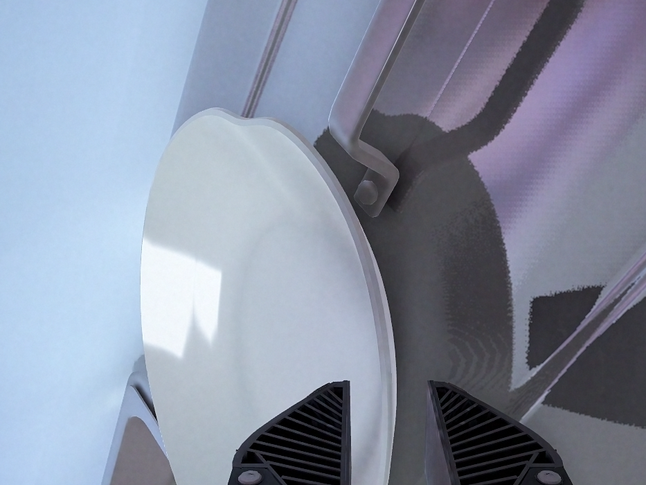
Say whether the arm needs to shift left or right to align with point <471, 359>. Return JSON.

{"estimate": "right"}

Which way is point <354, 41> from the fingertips, left or right, and how far? (in centimeters) Return JSON. Positive means right.

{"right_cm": -0.3}

how far to point <306, 270> from the fingertips
(in centimeters) Return JSON.

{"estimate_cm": 8.3}

What forward advance puts the fingertips level with point <354, 41>? (in centimeters) Return JSON.

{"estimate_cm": 6.8}

